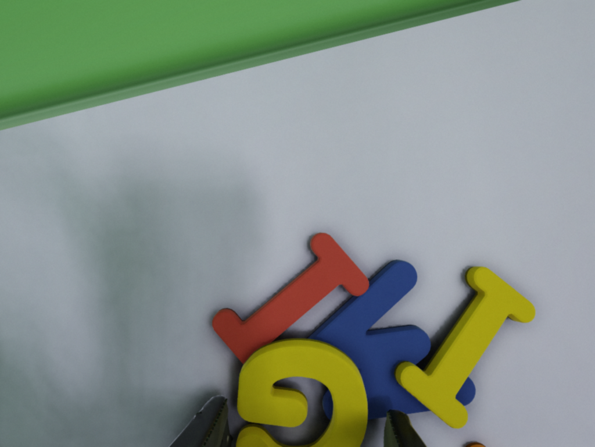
Is the gap between the camera and point <297, 291> smaller than 21 cm? Write 1 for yes and 0 for no.
Answer:
1
Estimate depth: point <281, 387>. A rough figure will do.
Answer:
roughly 9 cm
11 cm — is point <396, 417> closer than that to the camera? Write 1 for yes and 0 for no.
Answer:
1
